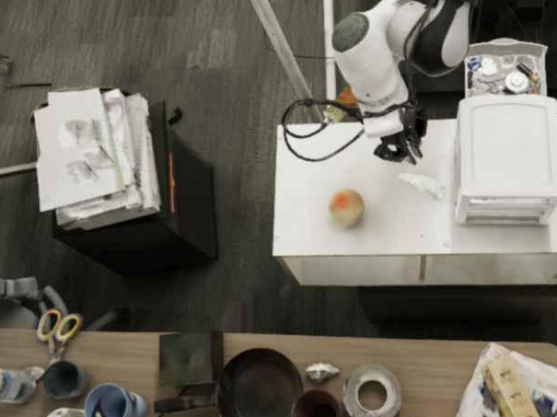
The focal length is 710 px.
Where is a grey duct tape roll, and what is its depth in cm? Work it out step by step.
Location: (386, 410)
Edges: (342, 395), (401, 395)
Size in pixels = 401 − 342 = 59 px
Real size ≈ 11.3 cm
Depth = focal length × real size ÷ size in pixels = 710 × 11.3 ÷ 59 = 136.0 cm
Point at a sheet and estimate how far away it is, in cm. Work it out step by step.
Location: (73, 169)
Edges: (37, 154), (115, 133)
Size in pixels = √((115 − 37)² + (154 − 133)²) = 81 px
Real size ≈ 20.8 cm
Depth = focal length × real size ÷ size in pixels = 710 × 20.8 ÷ 81 = 182.3 cm
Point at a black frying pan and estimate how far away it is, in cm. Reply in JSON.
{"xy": [261, 380], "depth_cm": 145.1}
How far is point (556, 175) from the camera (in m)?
1.276
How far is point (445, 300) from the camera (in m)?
1.762
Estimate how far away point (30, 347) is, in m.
1.540
